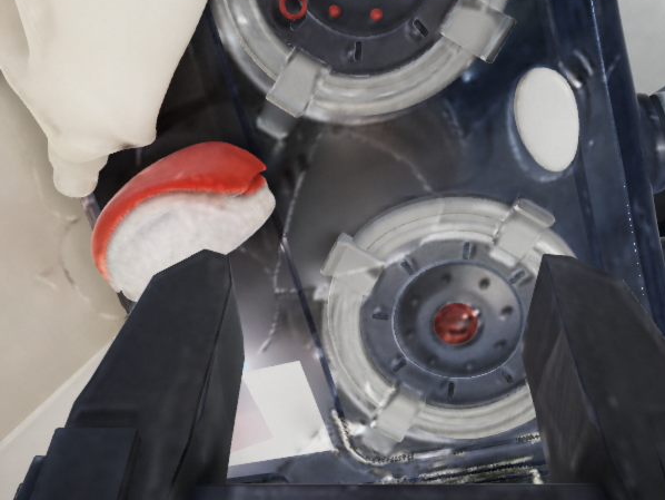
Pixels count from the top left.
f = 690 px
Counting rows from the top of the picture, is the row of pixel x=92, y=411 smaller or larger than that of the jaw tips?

larger

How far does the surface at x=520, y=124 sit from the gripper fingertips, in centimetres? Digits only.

8.9

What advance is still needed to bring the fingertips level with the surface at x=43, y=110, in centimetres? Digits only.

7.8

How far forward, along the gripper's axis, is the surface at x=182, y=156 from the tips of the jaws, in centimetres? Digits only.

7.8

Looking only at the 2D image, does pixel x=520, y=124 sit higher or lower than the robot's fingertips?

higher

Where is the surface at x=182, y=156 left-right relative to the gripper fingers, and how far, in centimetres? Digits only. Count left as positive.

5.5

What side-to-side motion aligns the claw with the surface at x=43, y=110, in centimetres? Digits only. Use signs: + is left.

9.0

